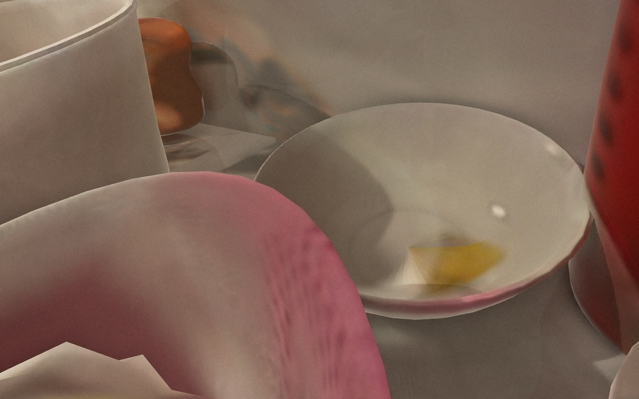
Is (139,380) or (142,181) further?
(142,181)

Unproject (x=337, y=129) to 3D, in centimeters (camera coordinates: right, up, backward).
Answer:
(1.0, 4.1, -24.6)

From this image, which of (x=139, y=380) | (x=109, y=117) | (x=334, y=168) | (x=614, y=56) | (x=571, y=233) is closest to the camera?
(x=139, y=380)

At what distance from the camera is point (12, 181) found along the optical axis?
0.162 meters

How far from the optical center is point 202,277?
144 millimetres

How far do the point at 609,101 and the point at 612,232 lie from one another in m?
0.044

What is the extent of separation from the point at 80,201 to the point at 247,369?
79 mm

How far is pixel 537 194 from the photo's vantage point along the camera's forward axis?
0.195 m

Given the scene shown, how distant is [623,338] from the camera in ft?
0.517

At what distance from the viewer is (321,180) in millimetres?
239

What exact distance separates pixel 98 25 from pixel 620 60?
0.193 meters

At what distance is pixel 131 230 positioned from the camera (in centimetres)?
14.1

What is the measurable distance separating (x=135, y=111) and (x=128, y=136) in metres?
0.013

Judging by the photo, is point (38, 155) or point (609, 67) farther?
point (38, 155)

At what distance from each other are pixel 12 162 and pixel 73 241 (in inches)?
1.96

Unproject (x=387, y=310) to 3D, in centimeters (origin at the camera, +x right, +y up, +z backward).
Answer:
(2.2, -3.6, -13.8)

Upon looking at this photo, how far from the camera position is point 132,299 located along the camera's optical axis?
14.7 cm

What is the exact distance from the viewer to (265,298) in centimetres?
12.8

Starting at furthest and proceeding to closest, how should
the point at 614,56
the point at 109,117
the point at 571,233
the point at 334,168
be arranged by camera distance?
1. the point at 334,168
2. the point at 109,117
3. the point at 571,233
4. the point at 614,56

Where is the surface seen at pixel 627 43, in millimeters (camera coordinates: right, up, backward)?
(89, 45, -122)

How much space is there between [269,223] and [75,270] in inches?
2.76

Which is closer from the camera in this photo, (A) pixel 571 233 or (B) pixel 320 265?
(B) pixel 320 265

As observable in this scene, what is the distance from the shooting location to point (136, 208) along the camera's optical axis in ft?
0.457
